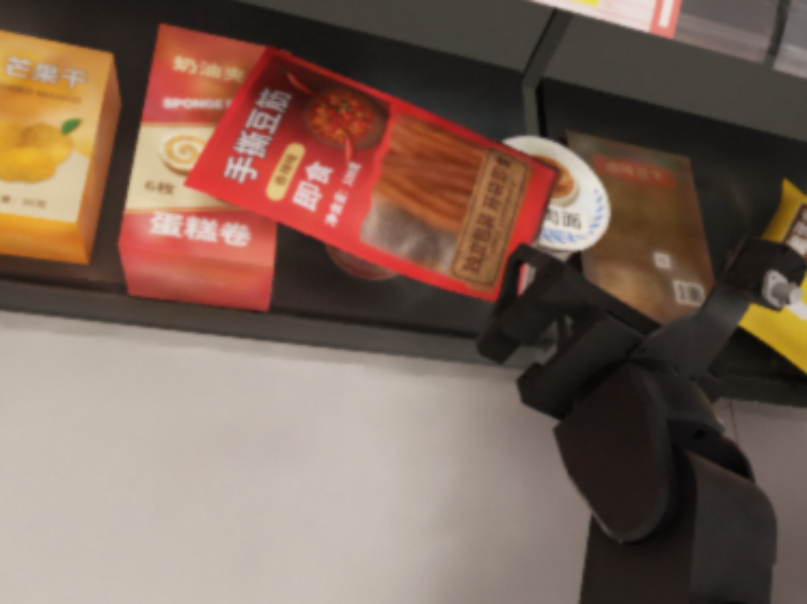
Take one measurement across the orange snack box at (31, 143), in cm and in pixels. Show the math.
True size ≈ 19.1 cm
Edges: (10, 254), (52, 41)
Size in pixels = sqrt((52 - 10)^2 + (254 - 41)^2) = 217 px
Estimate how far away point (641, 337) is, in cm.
34.1
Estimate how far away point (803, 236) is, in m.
0.746
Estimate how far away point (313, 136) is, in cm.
52.6
